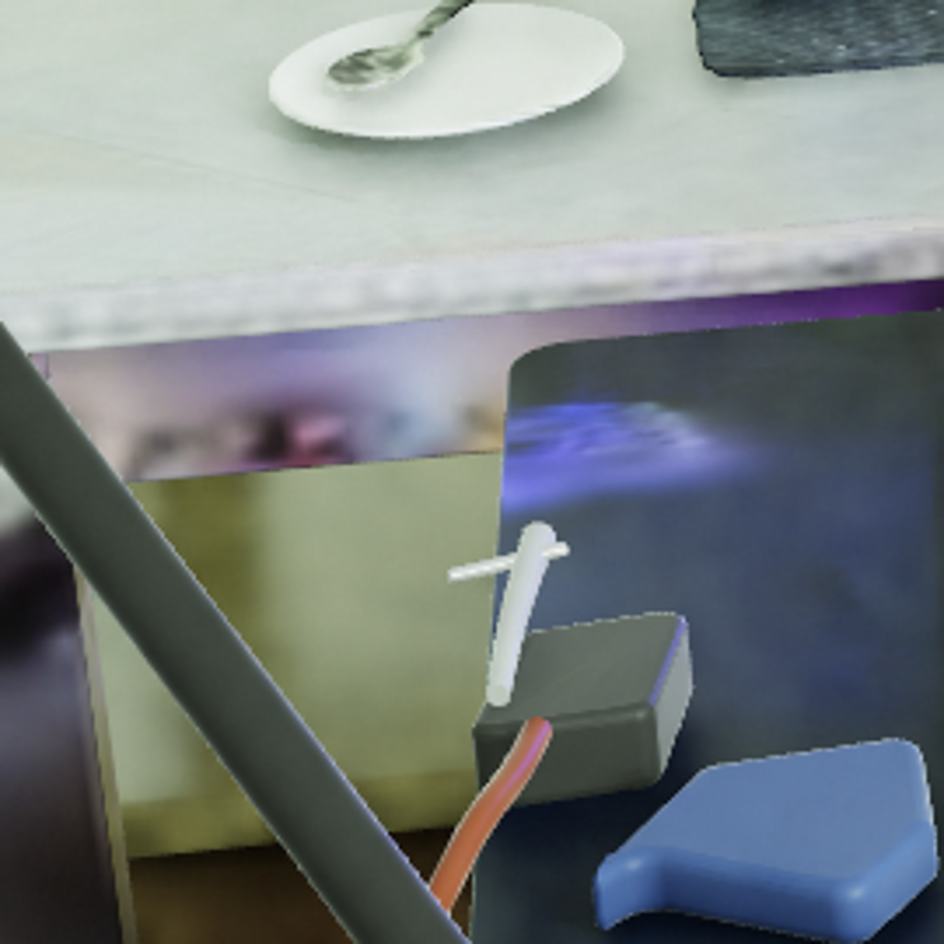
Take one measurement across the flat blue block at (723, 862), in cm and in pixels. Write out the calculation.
Real size ~ 11.1 cm
Edge pixels: (591, 881), (936, 832)
Apparent size = sqrt((936 - 591)**2 + (881 - 832)**2) = 348 px
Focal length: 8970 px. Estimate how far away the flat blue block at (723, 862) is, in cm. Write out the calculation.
Distance from the camera = focal length * real size / apparent size = 8970 * 11.1 / 348 = 286.1 cm
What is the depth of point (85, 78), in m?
3.578
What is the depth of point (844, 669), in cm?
304.1
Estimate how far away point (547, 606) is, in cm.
311.0
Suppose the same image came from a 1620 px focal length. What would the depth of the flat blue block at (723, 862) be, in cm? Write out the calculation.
Distance from the camera = focal length * real size / apparent size = 1620 * 11.1 / 348 = 51.7 cm
